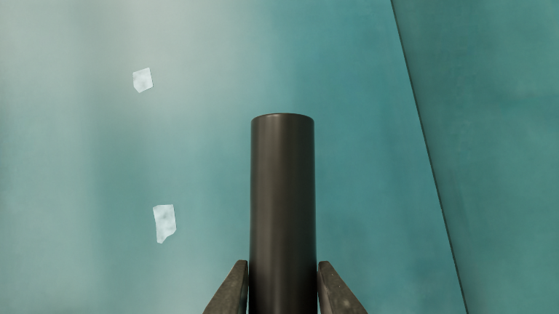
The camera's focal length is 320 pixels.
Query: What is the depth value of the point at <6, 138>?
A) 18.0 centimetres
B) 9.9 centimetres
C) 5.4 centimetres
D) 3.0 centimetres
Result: A
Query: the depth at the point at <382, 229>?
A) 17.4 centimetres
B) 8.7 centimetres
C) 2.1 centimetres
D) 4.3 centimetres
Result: A
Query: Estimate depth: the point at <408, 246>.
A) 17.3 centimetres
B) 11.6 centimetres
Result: A
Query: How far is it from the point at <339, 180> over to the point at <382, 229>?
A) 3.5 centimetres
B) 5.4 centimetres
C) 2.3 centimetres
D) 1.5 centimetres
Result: A
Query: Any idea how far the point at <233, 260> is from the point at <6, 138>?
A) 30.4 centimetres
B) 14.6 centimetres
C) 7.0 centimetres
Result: B
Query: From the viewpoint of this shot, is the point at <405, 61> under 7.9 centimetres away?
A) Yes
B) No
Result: B
